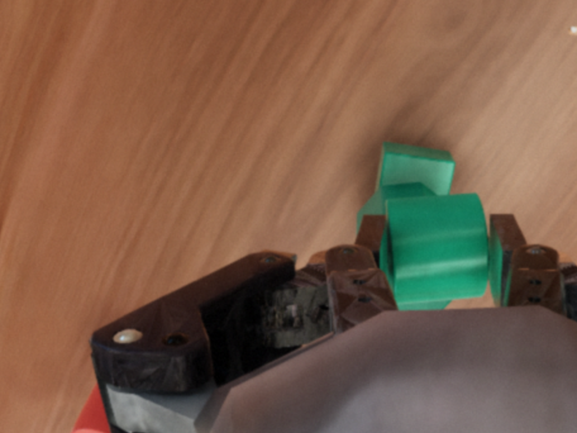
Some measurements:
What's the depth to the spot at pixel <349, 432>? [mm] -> 48
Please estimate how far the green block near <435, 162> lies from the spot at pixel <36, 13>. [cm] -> 17.8
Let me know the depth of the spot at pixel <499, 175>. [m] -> 0.253
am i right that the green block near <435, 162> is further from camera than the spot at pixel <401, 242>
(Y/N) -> Y
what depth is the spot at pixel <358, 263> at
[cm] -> 14.7
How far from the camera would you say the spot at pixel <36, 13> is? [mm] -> 247
